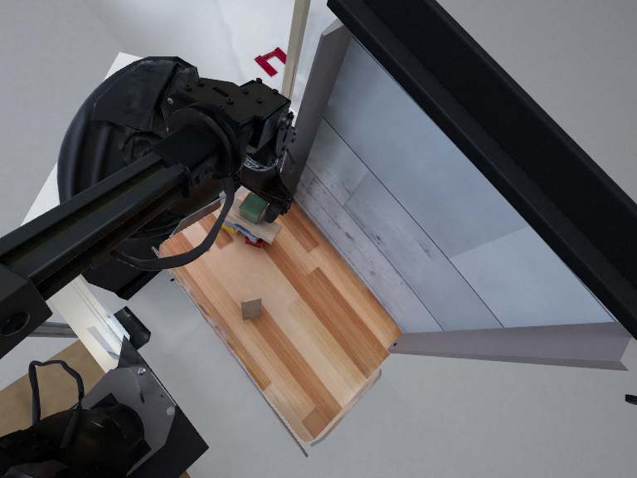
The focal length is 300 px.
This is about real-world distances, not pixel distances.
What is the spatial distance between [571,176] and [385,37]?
0.168 metres

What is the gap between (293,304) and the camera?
511 millimetres

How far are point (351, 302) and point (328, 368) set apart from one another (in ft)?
0.383

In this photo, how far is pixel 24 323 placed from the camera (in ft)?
0.341

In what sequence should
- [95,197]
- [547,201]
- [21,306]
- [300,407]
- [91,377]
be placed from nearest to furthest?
1. [21,306]
2. [95,197]
3. [547,201]
4. [300,407]
5. [91,377]

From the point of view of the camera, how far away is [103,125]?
535 mm

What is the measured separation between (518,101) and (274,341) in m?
0.438

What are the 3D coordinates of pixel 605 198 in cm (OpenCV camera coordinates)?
(18.6, -2.6, 19.1)

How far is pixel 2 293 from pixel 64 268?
29 millimetres

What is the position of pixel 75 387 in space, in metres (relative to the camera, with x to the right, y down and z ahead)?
(-0.571, 0.347, 0.694)

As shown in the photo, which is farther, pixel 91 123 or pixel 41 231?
pixel 91 123

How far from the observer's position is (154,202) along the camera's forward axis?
158mm

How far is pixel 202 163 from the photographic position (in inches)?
6.63

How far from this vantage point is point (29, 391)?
673 millimetres

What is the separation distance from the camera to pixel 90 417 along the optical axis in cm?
29.6

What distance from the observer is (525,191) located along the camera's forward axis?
0.214 metres

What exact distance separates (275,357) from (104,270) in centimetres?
53.6

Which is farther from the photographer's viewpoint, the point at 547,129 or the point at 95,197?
the point at 547,129

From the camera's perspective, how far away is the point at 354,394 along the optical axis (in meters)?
0.487

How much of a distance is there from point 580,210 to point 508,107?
0.088m

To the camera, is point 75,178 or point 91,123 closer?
point 75,178

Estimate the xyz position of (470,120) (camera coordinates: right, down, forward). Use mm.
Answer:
(116, -90, 225)

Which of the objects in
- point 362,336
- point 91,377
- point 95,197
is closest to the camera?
point 95,197
